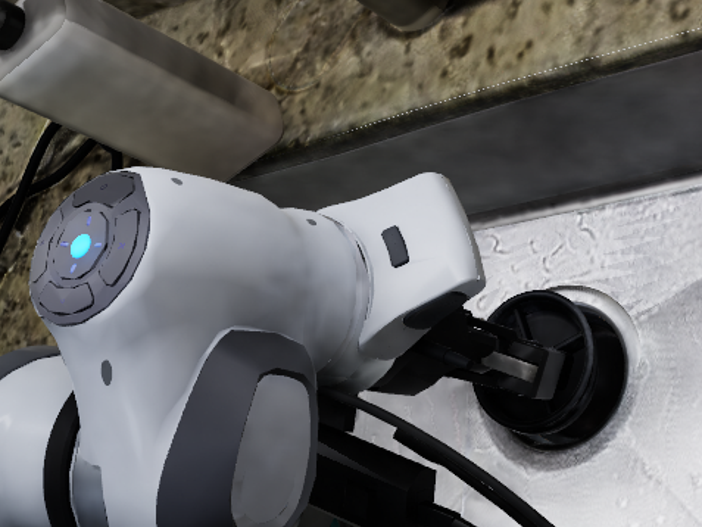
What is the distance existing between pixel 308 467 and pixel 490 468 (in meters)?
0.286

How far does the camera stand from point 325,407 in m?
0.740

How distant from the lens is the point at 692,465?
0.819 metres

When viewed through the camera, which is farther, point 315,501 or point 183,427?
point 315,501

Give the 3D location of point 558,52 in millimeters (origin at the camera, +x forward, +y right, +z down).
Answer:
(767, 110, -112)

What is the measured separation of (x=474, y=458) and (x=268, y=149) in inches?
9.14

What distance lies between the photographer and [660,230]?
34.39 inches

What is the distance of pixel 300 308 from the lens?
0.655 meters

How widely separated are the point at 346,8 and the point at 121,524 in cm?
38.2

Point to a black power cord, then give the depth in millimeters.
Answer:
(12,212), 996 millimeters

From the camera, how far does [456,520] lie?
69.2 centimetres

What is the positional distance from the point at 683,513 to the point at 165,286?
0.366 m

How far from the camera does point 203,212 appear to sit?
61.4 cm

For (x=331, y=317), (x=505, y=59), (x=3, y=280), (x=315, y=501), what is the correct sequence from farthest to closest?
1. (x=3, y=280)
2. (x=505, y=59)
3. (x=315, y=501)
4. (x=331, y=317)

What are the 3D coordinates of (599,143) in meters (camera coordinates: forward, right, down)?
(0.844, 0.145, -0.070)

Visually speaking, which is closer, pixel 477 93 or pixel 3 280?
pixel 477 93

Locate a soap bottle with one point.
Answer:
(66,59)

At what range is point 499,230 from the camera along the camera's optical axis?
0.946 m

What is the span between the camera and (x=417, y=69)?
826 mm
